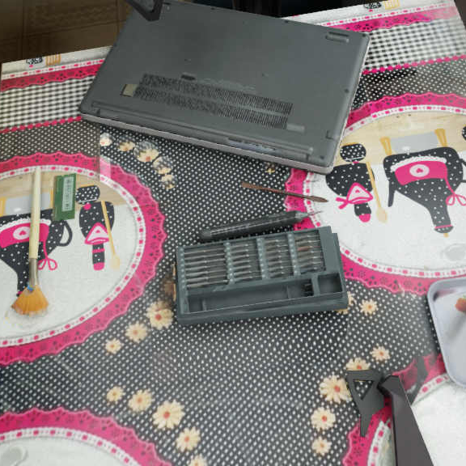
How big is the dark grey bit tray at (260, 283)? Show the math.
Real size ≈ 18.1 cm
Edges: (178, 284), (338, 261)
Size in the image = √((338 − 178)² + (284 − 261)²) = 162 px
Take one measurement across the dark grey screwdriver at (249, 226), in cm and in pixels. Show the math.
Real size ≈ 13.7 cm
Edges: (198, 237), (308, 214)
Size in the image = √((308 − 198)² + (237 − 214)²) = 112 px
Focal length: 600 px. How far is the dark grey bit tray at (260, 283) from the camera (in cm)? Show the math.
Depth = focal length × real size ÷ size in the image = 600 × 18.1 ÷ 162 = 67.0 cm
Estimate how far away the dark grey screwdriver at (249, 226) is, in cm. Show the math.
Depth = focal length × real size ÷ size in the image = 600 × 13.7 ÷ 112 = 73.4 cm
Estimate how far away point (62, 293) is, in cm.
73.2
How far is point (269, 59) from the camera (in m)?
0.837
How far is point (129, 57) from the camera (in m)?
0.859
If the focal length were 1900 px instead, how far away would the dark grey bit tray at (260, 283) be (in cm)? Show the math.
Depth = focal length × real size ÷ size in the image = 1900 × 18.1 ÷ 162 = 212.3 cm
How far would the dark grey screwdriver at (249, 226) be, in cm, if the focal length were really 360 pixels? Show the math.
Depth = focal length × real size ÷ size in the image = 360 × 13.7 ÷ 112 = 44.0 cm
